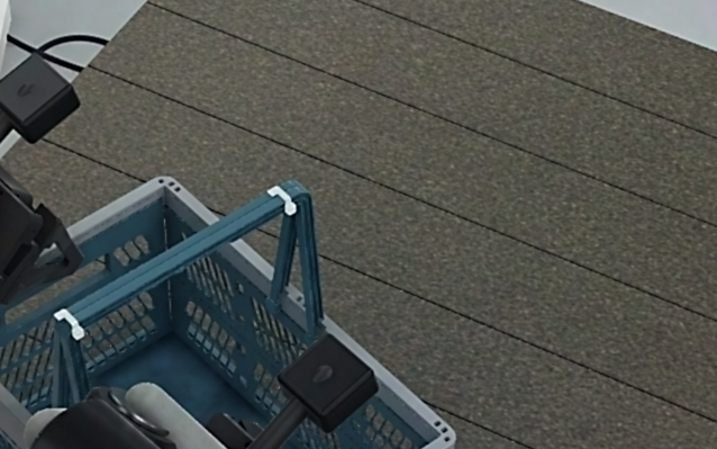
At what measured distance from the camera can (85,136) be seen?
6.722ft

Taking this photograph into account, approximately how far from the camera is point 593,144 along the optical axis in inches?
80.59

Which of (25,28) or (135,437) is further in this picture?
(25,28)

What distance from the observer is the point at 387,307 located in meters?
1.93

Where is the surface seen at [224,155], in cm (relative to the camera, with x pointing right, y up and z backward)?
(-10.1, 5.1, -203.6)

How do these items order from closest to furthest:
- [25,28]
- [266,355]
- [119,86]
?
[266,355] → [119,86] → [25,28]

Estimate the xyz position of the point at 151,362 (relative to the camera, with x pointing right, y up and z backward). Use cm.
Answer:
(-14.5, -9.6, -188.8)

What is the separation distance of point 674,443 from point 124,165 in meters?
0.47

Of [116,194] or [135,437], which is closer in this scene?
[135,437]

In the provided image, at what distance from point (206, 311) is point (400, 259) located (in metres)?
0.18

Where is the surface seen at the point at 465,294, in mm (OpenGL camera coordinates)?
(77, -50, -1940)

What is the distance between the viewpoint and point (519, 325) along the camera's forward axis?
192.0 cm

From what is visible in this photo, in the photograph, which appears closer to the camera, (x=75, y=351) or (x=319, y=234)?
(x=75, y=351)

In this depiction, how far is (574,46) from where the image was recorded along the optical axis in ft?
6.96

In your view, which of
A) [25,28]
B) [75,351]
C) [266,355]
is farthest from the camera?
[25,28]

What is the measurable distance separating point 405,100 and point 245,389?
1.065 feet

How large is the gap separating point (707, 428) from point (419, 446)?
0.26 meters

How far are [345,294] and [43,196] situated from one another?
24.4 cm

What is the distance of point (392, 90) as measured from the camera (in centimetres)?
208.6

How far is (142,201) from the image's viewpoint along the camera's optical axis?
1.80 m

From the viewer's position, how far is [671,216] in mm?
1995

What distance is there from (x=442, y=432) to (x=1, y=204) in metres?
0.31

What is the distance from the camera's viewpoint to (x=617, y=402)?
1872mm
